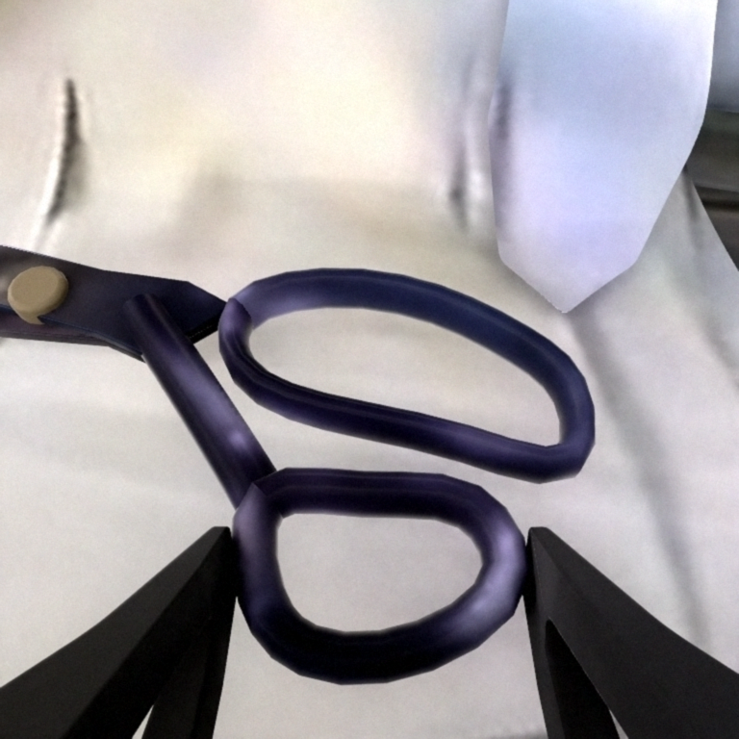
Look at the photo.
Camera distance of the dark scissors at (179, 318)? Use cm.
12.9 cm

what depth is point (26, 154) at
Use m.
0.239 m

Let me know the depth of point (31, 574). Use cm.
15.7 cm

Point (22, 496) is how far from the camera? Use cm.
16.7 cm

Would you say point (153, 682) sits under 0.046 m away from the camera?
No

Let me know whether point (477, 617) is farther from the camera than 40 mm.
Yes

